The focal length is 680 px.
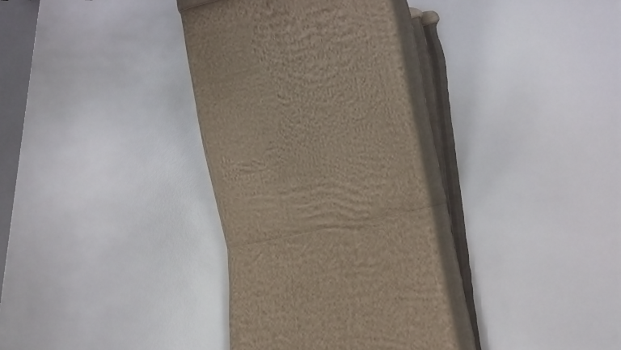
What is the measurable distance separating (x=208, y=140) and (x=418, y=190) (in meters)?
0.16

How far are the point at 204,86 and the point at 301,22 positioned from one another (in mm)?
88

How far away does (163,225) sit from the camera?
600mm

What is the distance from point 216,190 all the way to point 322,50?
0.432 ft

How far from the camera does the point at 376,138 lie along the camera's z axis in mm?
488

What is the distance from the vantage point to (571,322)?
0.42m

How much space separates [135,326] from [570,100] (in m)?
0.38

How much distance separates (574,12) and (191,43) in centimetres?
29.6

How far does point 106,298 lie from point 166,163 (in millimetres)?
133

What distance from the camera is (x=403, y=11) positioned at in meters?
0.48

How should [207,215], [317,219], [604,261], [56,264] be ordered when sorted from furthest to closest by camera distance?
[56,264] > [207,215] > [317,219] > [604,261]

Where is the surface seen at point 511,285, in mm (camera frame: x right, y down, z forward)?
(132, 73, 449)

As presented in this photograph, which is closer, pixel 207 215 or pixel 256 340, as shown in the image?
pixel 256 340

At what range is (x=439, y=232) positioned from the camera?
0.47m

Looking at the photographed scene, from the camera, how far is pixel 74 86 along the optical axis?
751 millimetres

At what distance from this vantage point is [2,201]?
6.440 ft

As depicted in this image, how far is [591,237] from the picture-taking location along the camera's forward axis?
0.44 meters

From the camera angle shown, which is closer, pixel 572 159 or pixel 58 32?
pixel 572 159

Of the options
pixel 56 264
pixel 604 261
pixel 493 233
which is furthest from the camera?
pixel 56 264

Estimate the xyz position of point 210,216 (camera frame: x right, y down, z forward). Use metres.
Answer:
(-0.085, 0.035, 0.583)

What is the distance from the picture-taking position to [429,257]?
1.527ft

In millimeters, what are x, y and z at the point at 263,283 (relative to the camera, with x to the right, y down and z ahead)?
(-34, 79, 498)

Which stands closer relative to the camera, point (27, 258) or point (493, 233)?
point (493, 233)
